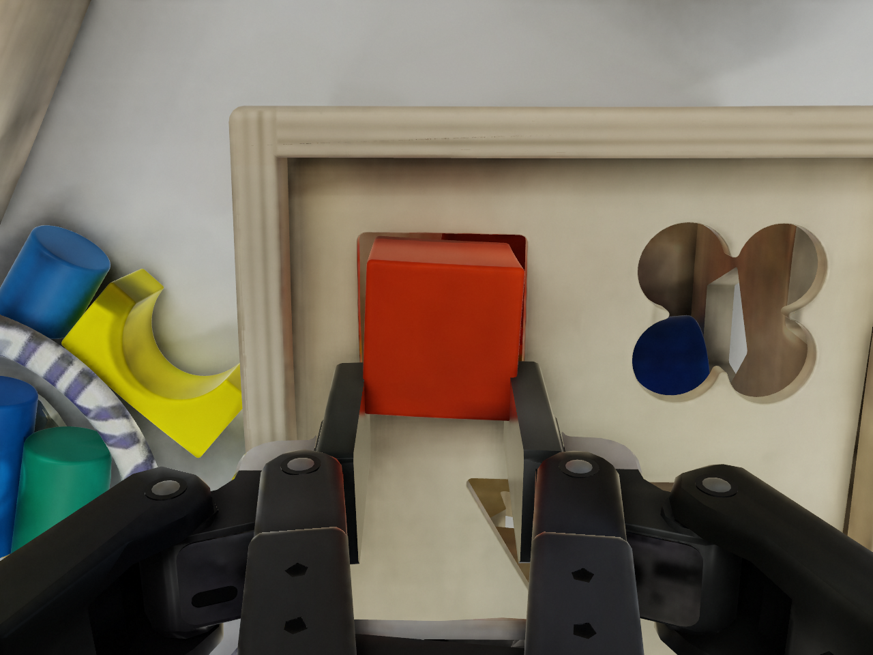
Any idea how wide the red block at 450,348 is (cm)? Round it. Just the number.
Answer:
3
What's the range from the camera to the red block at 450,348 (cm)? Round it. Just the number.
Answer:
16
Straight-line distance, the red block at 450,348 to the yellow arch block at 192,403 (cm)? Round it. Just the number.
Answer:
16
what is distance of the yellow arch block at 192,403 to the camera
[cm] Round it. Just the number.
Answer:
29
